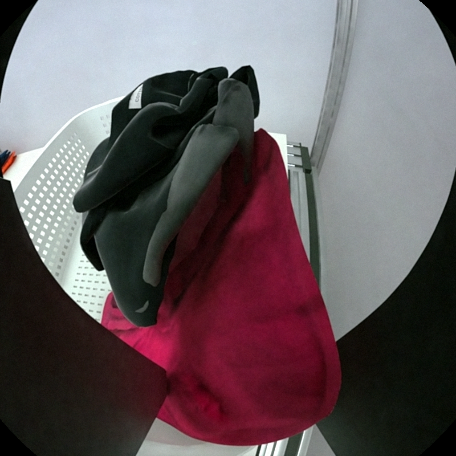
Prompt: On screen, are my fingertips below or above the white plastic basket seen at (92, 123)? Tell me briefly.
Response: The fingertips appear below the white plastic basket seen at (92, 123) in the picture.

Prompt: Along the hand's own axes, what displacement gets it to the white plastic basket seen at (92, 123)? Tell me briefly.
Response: It needs 8.5 in left, 9.4 in up and 6.2 in forward.

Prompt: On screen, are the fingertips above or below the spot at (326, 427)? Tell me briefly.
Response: In the photo, the fingertips are above the spot at (326, 427).

